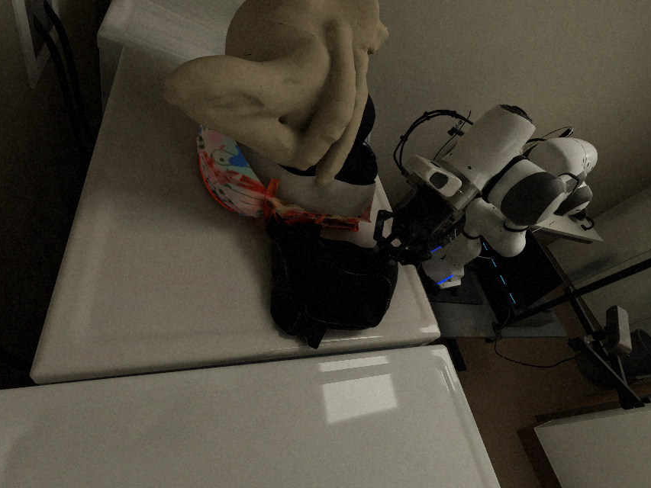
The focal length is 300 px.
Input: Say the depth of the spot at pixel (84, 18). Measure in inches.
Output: 45.0
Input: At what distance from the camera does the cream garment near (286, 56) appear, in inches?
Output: 15.3
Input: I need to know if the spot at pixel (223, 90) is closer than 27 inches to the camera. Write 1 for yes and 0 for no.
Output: 1
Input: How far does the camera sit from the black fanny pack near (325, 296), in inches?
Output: 18.3
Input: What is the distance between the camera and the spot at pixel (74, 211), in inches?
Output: 51.1
